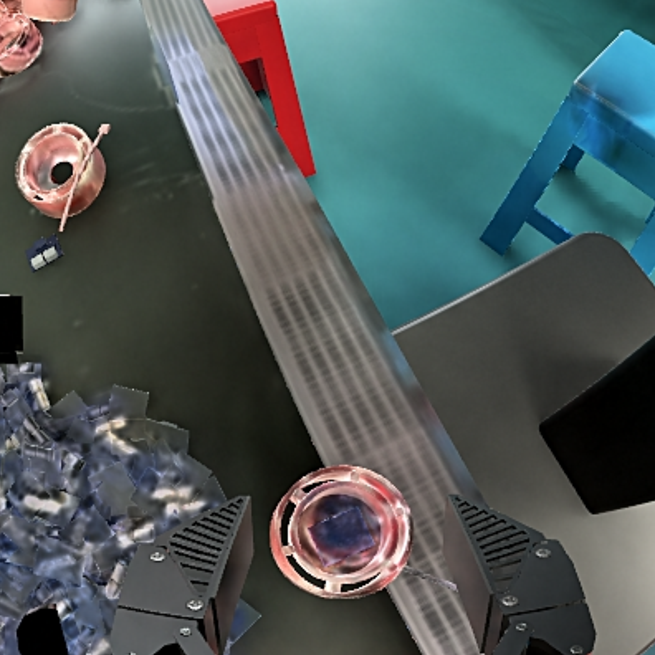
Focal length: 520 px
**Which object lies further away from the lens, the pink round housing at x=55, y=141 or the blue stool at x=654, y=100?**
blue stool

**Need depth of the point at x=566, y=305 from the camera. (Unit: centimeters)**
71.2

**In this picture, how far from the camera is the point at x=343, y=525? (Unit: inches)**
8.2

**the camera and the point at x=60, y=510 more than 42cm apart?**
no

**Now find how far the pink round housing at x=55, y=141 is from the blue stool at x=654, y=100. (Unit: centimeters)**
85.9

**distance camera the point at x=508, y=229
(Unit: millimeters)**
1039

